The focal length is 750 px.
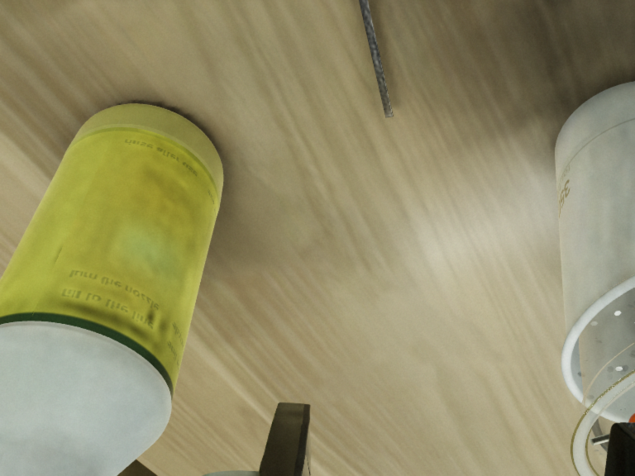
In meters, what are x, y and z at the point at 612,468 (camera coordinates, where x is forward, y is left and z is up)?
(0.155, -0.061, -0.048)

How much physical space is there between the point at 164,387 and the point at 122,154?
0.093 m

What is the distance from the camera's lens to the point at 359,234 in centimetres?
35.4

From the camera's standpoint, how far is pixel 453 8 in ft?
0.898

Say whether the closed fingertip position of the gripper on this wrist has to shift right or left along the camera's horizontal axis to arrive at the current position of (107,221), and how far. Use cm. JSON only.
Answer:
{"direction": "left", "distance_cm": 10.1}

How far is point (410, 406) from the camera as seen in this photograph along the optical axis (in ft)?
1.472

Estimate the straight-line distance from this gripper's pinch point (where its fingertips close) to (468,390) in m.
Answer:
0.277

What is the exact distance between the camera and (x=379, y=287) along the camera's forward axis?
37.9 centimetres

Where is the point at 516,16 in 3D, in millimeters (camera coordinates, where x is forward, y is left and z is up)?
(274, -73, 81)

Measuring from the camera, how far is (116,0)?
0.280m

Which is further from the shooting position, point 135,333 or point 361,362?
point 361,362

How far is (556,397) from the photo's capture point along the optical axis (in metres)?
0.434

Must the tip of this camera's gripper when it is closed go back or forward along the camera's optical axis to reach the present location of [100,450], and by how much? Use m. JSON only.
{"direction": "forward", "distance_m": 0.055}

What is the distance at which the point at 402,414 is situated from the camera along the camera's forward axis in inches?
17.92

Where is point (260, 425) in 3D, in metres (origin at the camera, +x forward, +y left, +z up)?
(0.473, 0.036, -0.118)

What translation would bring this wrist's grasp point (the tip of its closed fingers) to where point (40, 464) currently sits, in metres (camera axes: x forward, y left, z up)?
(0.041, 0.106, -0.018)

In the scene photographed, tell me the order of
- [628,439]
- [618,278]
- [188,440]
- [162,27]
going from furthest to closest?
[188,440], [162,27], [618,278], [628,439]

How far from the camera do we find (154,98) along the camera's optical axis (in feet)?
1.013

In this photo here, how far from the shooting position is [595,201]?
25.2cm

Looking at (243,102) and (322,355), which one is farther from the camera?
(322,355)

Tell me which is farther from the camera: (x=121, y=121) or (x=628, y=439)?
(x=121, y=121)

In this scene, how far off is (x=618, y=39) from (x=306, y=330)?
0.701ft

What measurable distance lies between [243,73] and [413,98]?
6.9 centimetres

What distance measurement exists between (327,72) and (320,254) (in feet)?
0.332

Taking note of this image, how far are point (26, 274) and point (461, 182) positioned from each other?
7.23 inches

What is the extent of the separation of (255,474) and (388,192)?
21.7 centimetres

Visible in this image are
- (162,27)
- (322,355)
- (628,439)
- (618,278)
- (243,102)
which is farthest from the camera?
(322,355)
